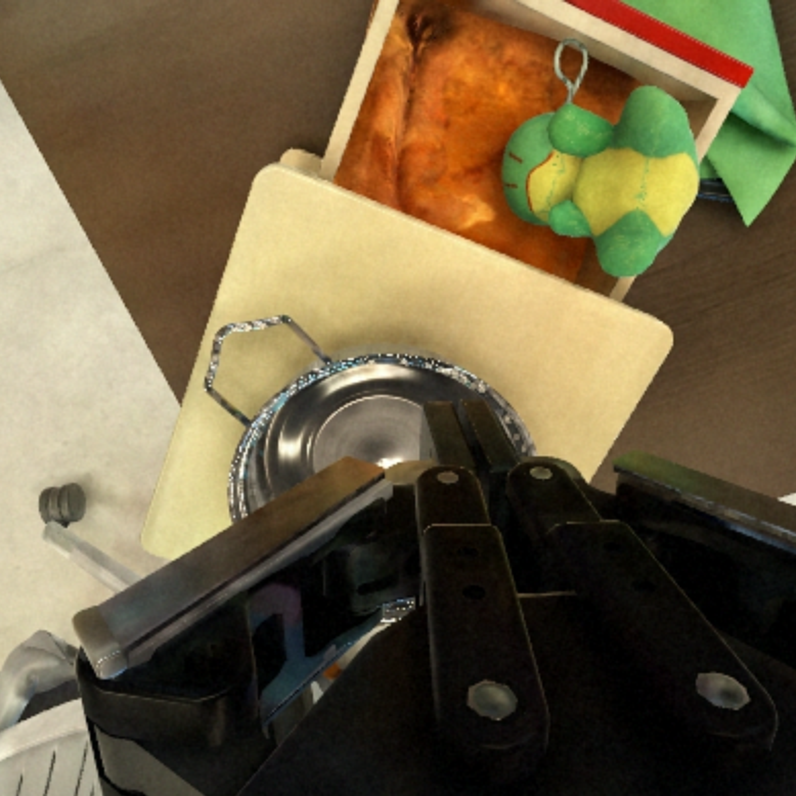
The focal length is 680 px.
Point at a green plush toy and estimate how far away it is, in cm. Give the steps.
Location: (578, 154)
Endpoints: (528, 118), (685, 210)
Span in the image = sqrt((685 - 528)^2 + (210 - 118)^2) = 182 px
Actual span: about 5.8 cm
Distance from the camera = focal length * actual span / span in the image = 680 * 5.8 / 182 = 21.7 cm
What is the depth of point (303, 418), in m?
0.24
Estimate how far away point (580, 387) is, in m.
0.24
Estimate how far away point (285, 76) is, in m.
0.29
